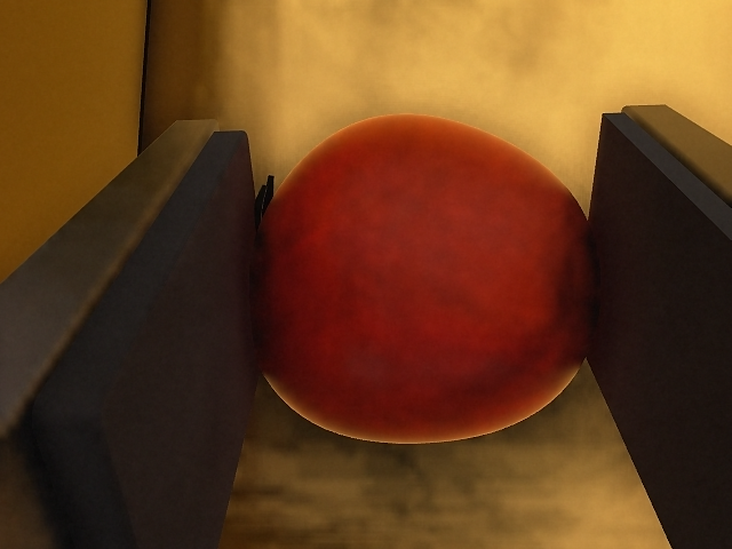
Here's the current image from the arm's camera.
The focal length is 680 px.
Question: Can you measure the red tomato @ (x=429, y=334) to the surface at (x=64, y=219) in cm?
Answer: 4.3 centimeters.

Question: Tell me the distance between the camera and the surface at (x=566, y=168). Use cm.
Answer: 9.4 centimeters.

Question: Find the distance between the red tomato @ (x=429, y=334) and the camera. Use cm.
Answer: 5.6 centimeters.

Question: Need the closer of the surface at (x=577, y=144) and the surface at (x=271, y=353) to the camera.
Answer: The surface at (x=271, y=353).

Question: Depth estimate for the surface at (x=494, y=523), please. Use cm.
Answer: 9.4 centimeters.

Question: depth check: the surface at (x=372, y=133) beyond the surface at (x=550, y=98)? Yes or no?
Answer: No.

